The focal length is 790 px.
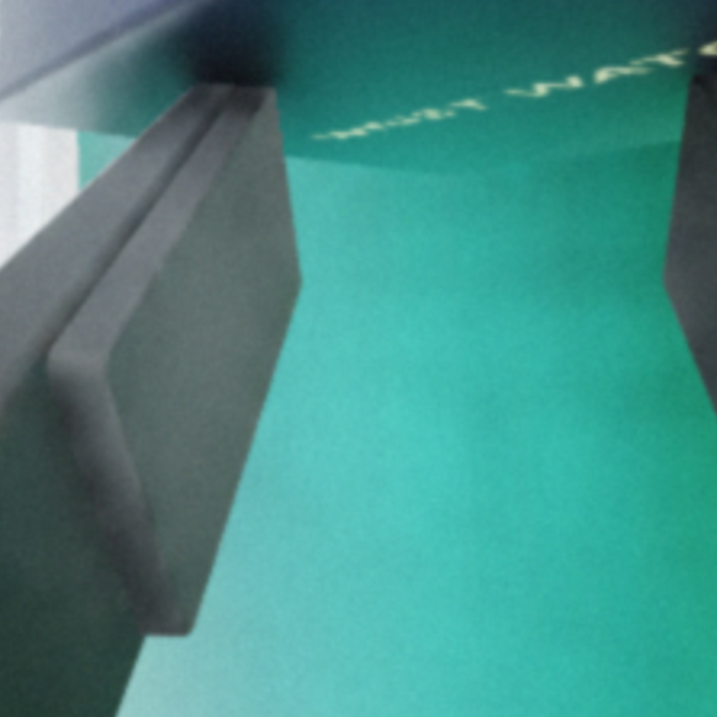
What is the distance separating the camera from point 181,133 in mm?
60

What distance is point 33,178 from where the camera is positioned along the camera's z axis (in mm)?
323

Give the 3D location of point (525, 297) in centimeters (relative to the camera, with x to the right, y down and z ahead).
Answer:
(3.3, -1.3, 15.2)

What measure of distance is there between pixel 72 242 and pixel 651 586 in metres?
0.12

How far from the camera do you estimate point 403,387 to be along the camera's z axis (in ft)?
0.59

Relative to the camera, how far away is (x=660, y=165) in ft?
0.42

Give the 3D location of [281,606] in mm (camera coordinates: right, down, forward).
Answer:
(-20, 64, 224)

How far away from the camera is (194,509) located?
0.173 feet

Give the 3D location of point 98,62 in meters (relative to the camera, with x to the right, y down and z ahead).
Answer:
(-0.021, -0.024, 0.062)

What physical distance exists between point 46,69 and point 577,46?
0.144 feet

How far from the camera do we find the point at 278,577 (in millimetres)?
224

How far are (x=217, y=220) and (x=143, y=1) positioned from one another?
0.01 m

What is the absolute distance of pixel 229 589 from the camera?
24.4 cm

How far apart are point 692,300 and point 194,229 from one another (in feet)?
0.14

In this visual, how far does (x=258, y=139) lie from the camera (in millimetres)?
65

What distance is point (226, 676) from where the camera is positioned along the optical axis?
248 mm

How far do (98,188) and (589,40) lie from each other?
1.45 inches
